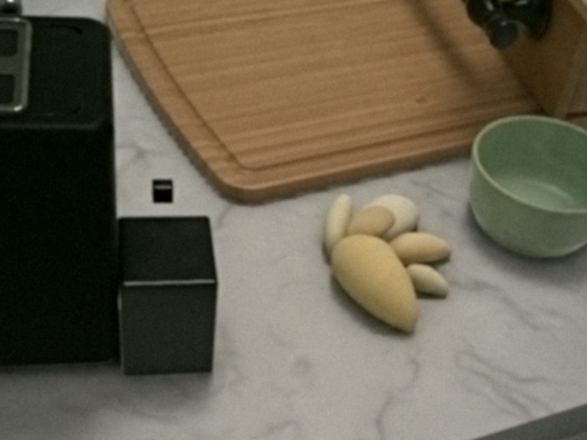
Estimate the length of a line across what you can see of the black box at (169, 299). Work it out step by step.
True span ≈ 9.8 cm
Edges: (166, 216), (172, 374)
Span in pixels = √((172 - 166)² + (374 - 216)²) = 158 px
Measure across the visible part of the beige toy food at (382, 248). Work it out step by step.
True span ≈ 9.7 cm
Edges: (333, 200), (425, 291)
Span in pixels = √((425 - 333)² + (291 - 200)²) = 129 px
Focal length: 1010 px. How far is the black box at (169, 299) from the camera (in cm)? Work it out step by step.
Depth = focal length × true span / span in pixels = 1010 × 9.8 / 158 = 62.6 cm
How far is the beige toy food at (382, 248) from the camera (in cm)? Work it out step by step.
Depth = focal length × true span / span in pixels = 1010 × 9.7 / 129 = 75.9 cm
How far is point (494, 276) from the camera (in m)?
0.731
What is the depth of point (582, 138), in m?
0.776
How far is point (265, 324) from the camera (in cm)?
67.1
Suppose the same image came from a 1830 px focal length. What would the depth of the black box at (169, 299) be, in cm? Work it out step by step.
Depth = focal length × true span / span in pixels = 1830 × 9.8 / 158 = 113.5 cm
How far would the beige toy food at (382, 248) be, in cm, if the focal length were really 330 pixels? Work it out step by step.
Depth = focal length × true span / span in pixels = 330 × 9.7 / 129 = 24.8 cm
